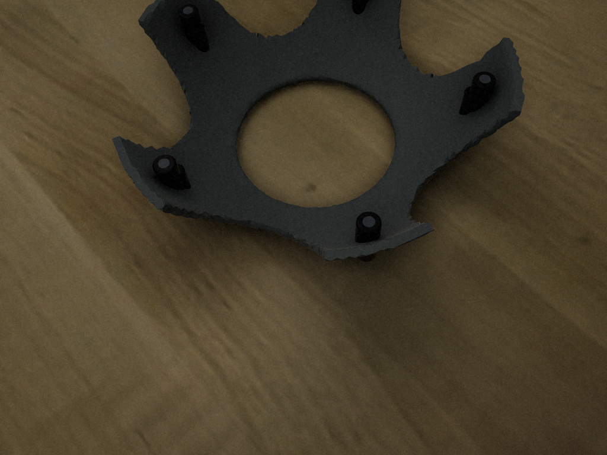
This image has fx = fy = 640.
Query: Compute the depth of the dark grey ring bracket at [363, 36] in camera coordinates.
Result: about 8.4 inches
Query: Need depth of the surface at [605, 311] from the camera.
Result: about 7.0 inches
Query: Judge whether the surface at [296, 259] lies more than 10 inches away from the camera. Yes or no?
Result: no
Query: Estimate the distance between the camera and the surface at [453, 370].
Result: about 6.7 inches
Query: Given the surface at [254, 121] and the surface at [47, 415], return the one farther from the camera.
Result: the surface at [254, 121]
